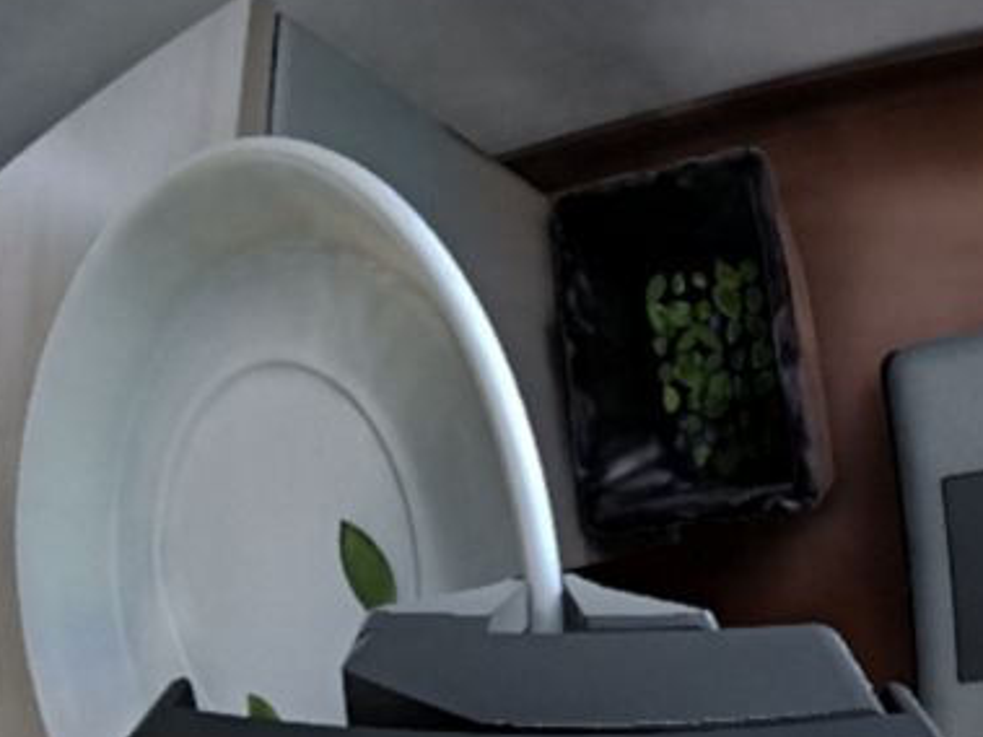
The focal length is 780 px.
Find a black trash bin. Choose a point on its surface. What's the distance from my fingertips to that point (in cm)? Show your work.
Where the fingertips would meet: at (547, 599), depth ≈ 18.3 cm
Black trash bin: at (654, 460), depth ≈ 79.0 cm
Forward = object depth - fingertip depth = 79.0 - 18.3 = 60.7 cm
Right of the fingertips ≈ 9.8 cm
Down from the fingertips ≈ 3.0 cm
Straight-line distance = √(forward² + right² + down²) = √(60.7² + 9.8² + 3.0²) = 61.6 cm
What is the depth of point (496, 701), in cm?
9.3
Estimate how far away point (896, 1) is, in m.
0.699
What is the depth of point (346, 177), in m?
0.198
